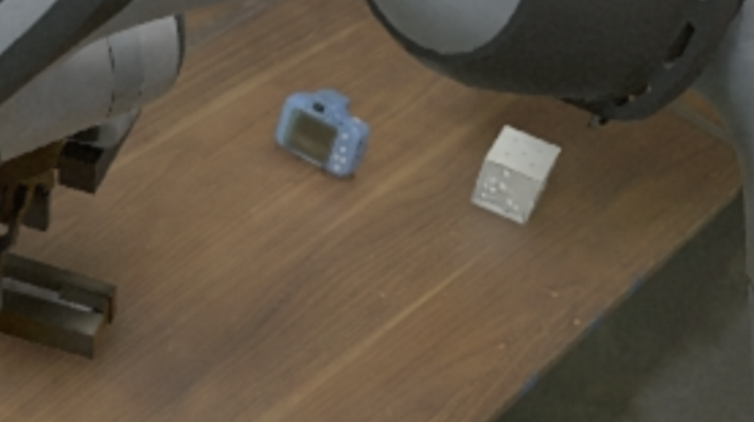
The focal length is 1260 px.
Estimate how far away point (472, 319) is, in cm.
104.4
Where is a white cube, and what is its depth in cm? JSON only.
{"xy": [507, 181], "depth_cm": 110.4}
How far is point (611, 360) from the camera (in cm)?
178.9
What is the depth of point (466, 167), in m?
1.17
